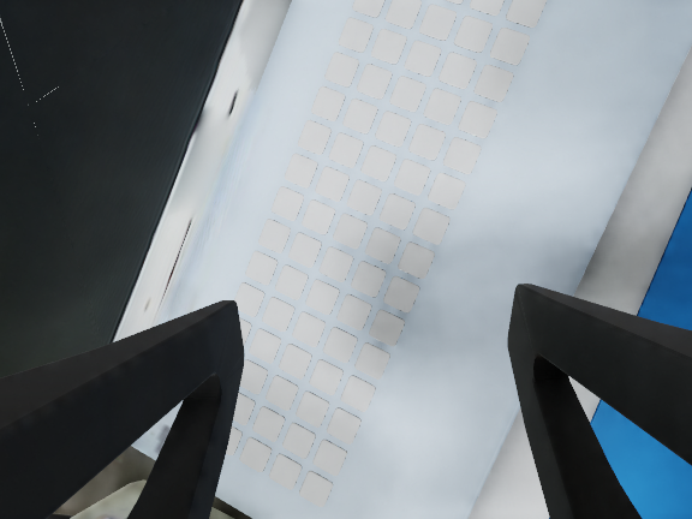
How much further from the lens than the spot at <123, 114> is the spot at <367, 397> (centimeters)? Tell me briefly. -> by 4.1 cm
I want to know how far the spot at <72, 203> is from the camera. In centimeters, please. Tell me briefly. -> Close to 20.5 cm.
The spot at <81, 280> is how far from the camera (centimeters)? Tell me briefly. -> Maybe 22.3 cm.
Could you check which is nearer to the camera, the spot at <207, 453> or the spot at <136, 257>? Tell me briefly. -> That would be the spot at <207, 453>.
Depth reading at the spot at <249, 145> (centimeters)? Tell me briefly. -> Somewhere near 26.7 cm.
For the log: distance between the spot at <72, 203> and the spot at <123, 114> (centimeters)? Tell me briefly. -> About 4.2 cm, straight-line.
